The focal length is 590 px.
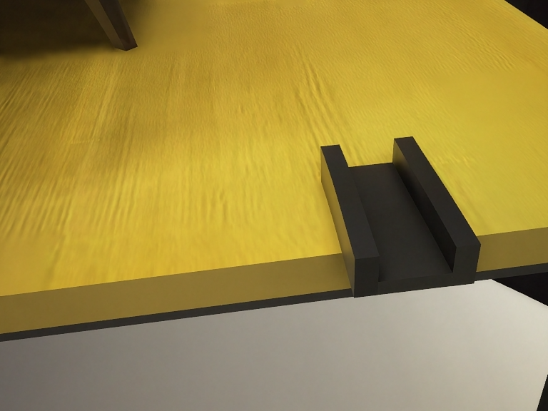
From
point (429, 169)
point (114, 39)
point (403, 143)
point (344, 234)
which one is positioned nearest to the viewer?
point (344, 234)

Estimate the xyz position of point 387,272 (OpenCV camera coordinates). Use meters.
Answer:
(0.052, 0.031, 0.273)

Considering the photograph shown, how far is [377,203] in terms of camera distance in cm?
31.8

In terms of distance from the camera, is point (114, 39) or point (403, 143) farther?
point (114, 39)

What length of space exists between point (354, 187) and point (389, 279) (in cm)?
5.6

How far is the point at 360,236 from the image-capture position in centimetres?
27.1

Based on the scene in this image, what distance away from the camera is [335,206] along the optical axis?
0.308 m

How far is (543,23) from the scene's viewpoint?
1.003m

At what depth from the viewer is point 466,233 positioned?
26.8cm

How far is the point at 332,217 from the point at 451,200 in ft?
0.209

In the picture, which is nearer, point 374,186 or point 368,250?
point 368,250

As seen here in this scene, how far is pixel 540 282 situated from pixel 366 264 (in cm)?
110.9

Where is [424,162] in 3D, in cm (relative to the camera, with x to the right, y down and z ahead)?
(8.1, -2.3, 31.8)

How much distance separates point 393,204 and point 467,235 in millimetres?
56

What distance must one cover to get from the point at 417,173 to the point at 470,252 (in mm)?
61

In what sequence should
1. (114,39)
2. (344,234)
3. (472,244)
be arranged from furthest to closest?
(114,39) > (344,234) > (472,244)

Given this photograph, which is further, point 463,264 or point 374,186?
point 374,186

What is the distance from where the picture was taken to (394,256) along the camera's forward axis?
28.2 centimetres

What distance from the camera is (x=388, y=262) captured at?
27.9cm

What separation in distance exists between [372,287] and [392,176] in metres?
0.089

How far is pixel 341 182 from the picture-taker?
1.009 feet

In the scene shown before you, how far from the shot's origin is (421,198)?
303 mm

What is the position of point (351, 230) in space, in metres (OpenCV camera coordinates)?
(0.036, 0.011, 0.275)
